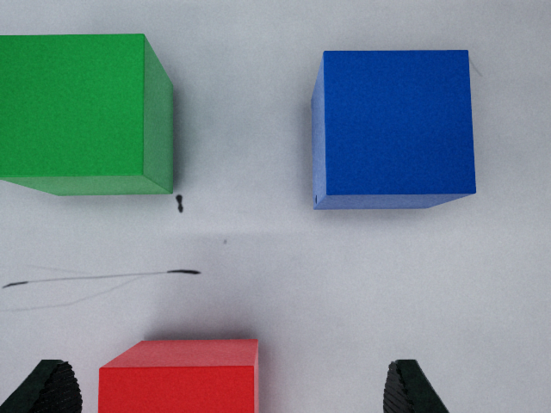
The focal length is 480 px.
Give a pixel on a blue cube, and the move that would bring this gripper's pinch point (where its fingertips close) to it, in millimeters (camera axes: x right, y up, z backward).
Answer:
[399,149], offset (51, 63, -40)

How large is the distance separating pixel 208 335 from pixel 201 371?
0.162 ft

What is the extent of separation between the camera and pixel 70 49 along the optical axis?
6.27 inches

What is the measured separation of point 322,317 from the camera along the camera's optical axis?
0.200 m

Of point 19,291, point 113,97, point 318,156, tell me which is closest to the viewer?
point 113,97

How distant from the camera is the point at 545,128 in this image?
0.210 meters

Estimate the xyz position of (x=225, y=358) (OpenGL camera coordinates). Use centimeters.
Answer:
(-1.7, -5.2, -16.2)

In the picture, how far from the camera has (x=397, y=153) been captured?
15.5 cm

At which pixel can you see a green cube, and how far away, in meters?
(77,83), 0.158 meters

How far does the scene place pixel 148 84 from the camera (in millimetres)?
165

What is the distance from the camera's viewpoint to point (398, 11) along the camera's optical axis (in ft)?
0.704

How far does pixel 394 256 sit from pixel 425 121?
6.8 centimetres

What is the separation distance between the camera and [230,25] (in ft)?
0.699

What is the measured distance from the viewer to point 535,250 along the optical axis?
20.4 cm

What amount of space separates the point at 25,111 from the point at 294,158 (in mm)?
104

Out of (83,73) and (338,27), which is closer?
(83,73)

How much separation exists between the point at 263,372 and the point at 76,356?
78mm

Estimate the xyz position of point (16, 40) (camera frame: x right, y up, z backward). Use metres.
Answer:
(-0.087, 0.056, -0.159)
